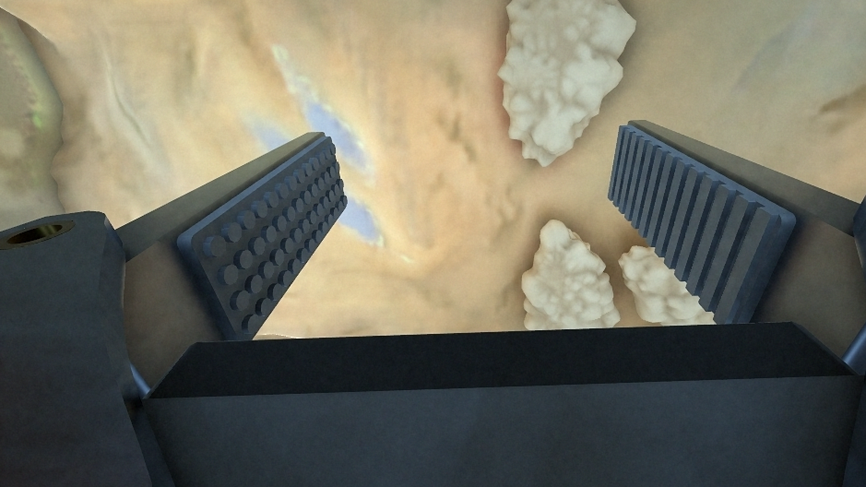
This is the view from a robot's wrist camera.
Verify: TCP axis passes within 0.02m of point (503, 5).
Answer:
No
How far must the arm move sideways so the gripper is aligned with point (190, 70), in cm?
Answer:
Left: 16.9cm
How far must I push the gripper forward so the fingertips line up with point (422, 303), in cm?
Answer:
About 8.0cm
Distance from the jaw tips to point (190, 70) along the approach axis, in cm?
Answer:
About 11.9cm
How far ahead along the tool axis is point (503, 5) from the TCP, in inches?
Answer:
About 4.0in
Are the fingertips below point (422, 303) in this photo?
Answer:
No
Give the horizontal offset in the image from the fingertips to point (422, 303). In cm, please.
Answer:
Left: 3.5cm
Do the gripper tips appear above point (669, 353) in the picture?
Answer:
Yes
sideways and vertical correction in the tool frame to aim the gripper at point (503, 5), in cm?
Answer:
Right: 1.6cm / up: 4.8cm
